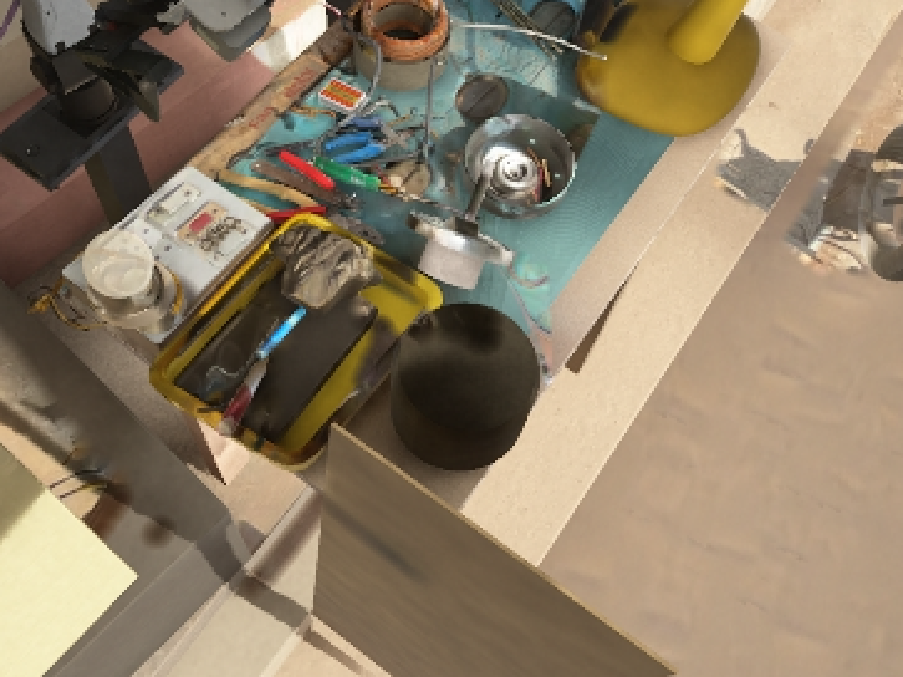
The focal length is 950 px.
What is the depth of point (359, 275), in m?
0.95
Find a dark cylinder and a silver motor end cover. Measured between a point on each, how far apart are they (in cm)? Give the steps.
Dark cylinder: at (444, 416), depth ≈ 87.2 cm
Silver motor end cover: at (511, 143), depth ≈ 115.7 cm
Gap in the image plane ≈ 31.5 cm
Depth gap = 115.7 − 87.2 = 28.5 cm
Straight-line distance = √(gap in the image plane² + depth gap²) = √(31.5² + 28.5²) = 42.5 cm
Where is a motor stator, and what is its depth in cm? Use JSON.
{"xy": [409, 3], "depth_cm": 119.1}
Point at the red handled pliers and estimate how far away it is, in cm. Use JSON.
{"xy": [289, 160], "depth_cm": 111.5}
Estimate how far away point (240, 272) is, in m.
1.01
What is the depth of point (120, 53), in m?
0.69
